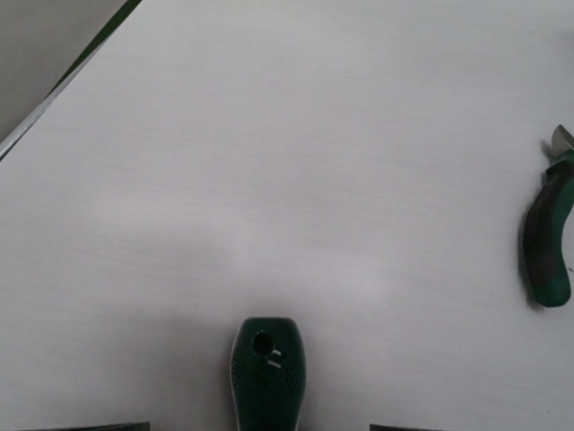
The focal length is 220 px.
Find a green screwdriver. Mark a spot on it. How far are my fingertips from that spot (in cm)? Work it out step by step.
Where the fingertips would meet: pixel (255, 416), depth ≈ 7.0 cm
Green screwdriver: pixel (274, 410), depth ≈ 8.4 cm
Forward = object depth - fingertip depth = 8.4 - 7.0 = 1.4 cm
Right of the fingertips ≈ 0.7 cm
Down from the fingertips ≈ 0.9 cm
Total distance = √(forward² + right² + down²) = √(1.4² + 0.7² + 0.9²) = 1.8 cm
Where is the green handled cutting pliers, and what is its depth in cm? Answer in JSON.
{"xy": [549, 277], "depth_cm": 12.4}
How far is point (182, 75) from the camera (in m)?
0.231
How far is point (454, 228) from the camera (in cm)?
15.2
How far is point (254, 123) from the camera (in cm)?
19.9
